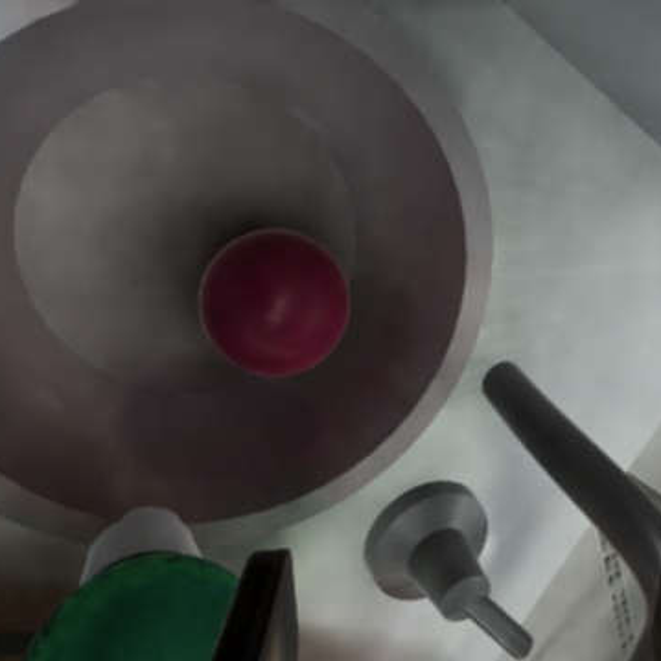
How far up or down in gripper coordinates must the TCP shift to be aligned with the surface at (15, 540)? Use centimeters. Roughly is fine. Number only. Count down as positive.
4
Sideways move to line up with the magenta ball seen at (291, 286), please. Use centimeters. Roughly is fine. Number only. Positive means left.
5
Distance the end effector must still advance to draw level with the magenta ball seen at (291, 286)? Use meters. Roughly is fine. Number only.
0.10
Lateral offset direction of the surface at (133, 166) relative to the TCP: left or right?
left
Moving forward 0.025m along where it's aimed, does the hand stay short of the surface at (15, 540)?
yes
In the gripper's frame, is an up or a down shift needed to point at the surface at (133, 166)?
up
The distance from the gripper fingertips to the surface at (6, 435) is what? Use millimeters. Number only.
141
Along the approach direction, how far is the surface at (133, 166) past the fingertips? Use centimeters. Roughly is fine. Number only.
12
